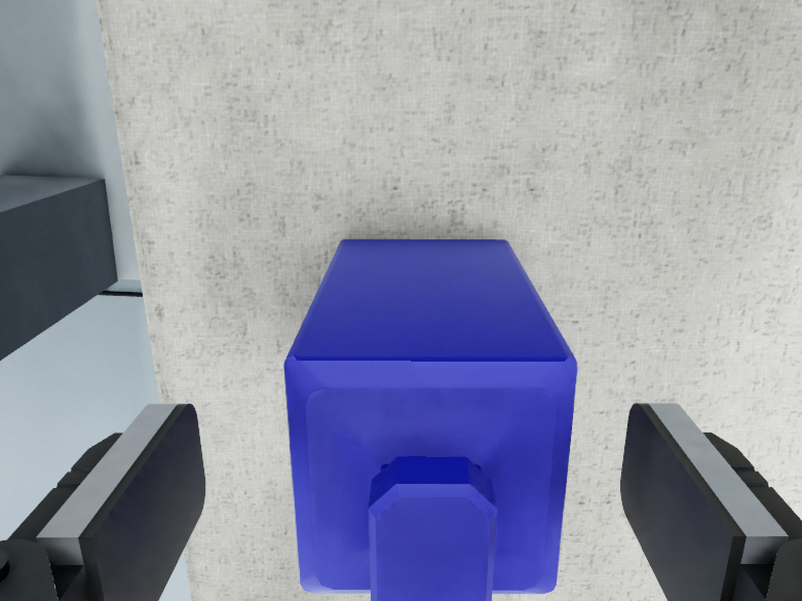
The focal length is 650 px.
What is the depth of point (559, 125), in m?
0.16
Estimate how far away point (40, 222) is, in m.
0.70
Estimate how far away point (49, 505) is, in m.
0.09
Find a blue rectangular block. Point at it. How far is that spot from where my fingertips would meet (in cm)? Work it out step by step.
Where the fingertips would meet: pixel (413, 443), depth ≈ 11.7 cm
Blue rectangular block: pixel (396, 511), depth ≈ 8.4 cm
Forward = object depth - fingertip depth = 8.4 - 11.7 = -3.3 cm
Right of the fingertips ≈ -0.2 cm
Down from the fingertips ≈ 0.2 cm
Straight-line distance = √(forward² + right² + down²) = √((-3.3)² + (-0.2)² + 0.2²) = 3.3 cm
